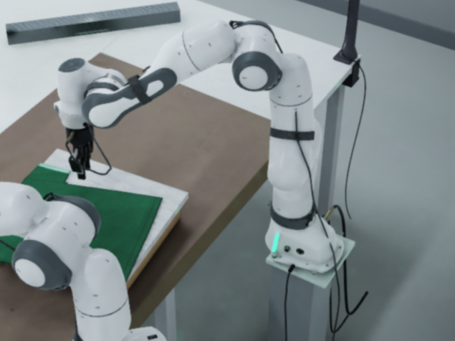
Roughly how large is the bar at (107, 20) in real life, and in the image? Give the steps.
Real size: about 62.0 cm
Edges: (6, 34), (180, 11)
Apparent size = sqrt((180 - 6)^2 + (34 - 11)^2) = 176 px
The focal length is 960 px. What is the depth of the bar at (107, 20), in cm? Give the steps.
Depth = focal length * real size / apparent size = 960 * 62.0 / 176 = 338.2 cm
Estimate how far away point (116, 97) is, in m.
2.368
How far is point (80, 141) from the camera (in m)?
2.552
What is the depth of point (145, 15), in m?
3.432
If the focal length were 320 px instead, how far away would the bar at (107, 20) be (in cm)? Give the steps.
Depth = focal length * real size / apparent size = 320 * 62.0 / 176 = 112.7 cm
